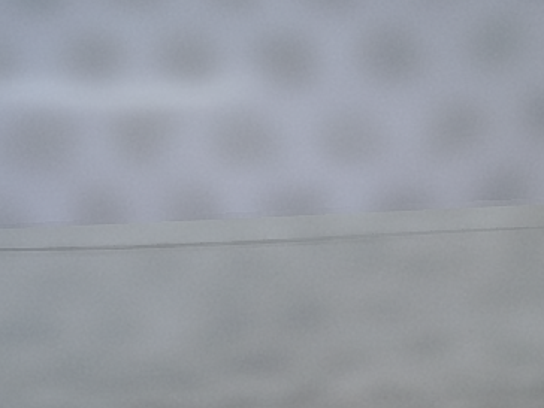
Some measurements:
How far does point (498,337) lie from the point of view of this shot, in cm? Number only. 7.7
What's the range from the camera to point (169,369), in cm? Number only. 7.8
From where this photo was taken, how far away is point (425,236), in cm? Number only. 7.1
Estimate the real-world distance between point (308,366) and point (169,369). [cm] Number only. 1.7
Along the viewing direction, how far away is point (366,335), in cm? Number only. 7.7
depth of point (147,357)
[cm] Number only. 7.7
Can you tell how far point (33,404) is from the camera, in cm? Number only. 8.3
